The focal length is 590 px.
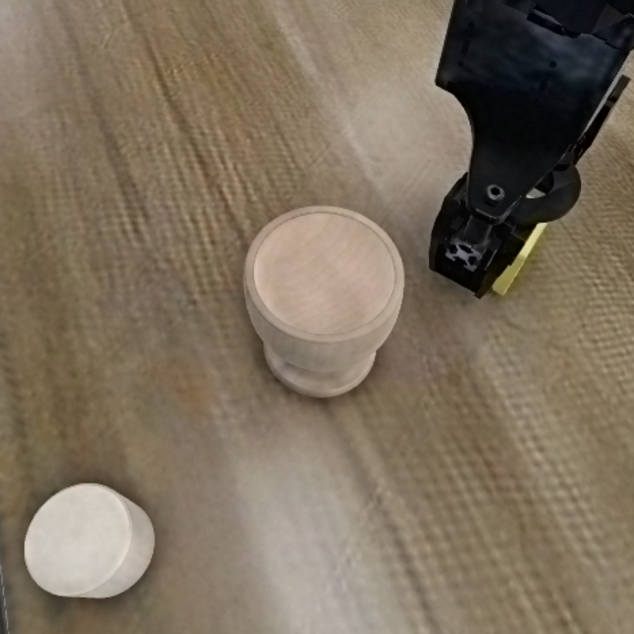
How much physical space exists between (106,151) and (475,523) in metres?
0.22

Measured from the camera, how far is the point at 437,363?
22.7 centimetres

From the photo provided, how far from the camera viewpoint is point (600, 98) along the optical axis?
0.15 metres

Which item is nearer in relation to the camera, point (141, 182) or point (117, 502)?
point (117, 502)

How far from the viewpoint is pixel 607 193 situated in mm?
265

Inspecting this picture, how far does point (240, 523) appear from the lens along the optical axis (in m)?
0.20

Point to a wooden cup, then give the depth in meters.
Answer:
[331,293], 0.207 meters

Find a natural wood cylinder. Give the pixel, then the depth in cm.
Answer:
(82, 528), 17.0 cm

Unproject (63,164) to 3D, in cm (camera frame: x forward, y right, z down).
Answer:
(26.3, -11.3, -6.8)

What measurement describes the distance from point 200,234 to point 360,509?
0.416 feet

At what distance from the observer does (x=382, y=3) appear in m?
0.32

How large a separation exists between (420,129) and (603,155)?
88 millimetres

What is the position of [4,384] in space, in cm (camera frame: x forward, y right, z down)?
(22.0, -11.3, 2.4)

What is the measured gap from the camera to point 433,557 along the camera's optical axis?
19.8cm

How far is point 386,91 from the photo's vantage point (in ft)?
0.95

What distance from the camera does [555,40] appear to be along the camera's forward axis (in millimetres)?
143

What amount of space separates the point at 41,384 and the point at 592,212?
237 millimetres

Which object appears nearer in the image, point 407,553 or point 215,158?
point 407,553

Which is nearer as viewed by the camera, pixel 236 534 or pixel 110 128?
pixel 236 534
